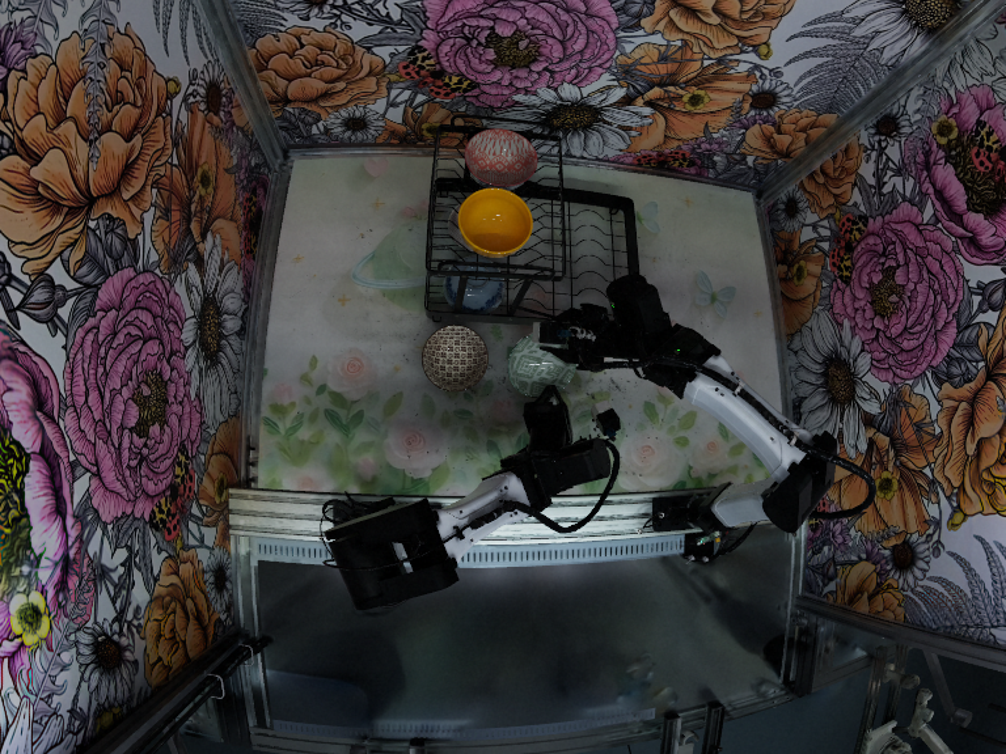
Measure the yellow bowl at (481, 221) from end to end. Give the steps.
Actual size: about 11.2 cm
Edges: (458, 223), (533, 223)
Size in the image = 533 - 458 = 75 px
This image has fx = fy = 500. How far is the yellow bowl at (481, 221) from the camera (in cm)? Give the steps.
Distance = focal length * actual size / size in the image = 500 * 11.2 / 75 = 74.7 cm
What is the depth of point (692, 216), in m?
1.057
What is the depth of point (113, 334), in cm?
47.0
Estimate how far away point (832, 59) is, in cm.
64.1
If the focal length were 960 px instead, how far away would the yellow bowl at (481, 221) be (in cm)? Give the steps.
Distance = focal length * actual size / size in the image = 960 * 11.2 / 75 = 143.4 cm
